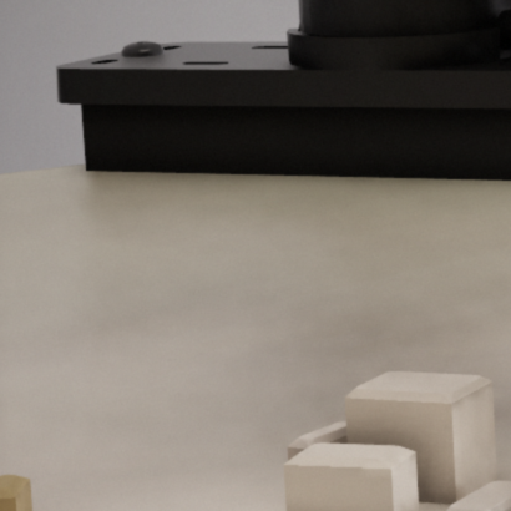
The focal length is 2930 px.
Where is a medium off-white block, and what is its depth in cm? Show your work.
Pixel: (374, 502)
Edge pixels: (284, 484), (417, 489)
Size in the image = √((417 − 284)² + (489 − 484)²) = 133 px
True size ≈ 2.0 cm
Depth = focal length × true size / size in the image = 2930 × 2.0 / 133 = 44.1 cm
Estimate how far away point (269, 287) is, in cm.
63.8
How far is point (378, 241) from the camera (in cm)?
69.0
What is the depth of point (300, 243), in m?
0.692
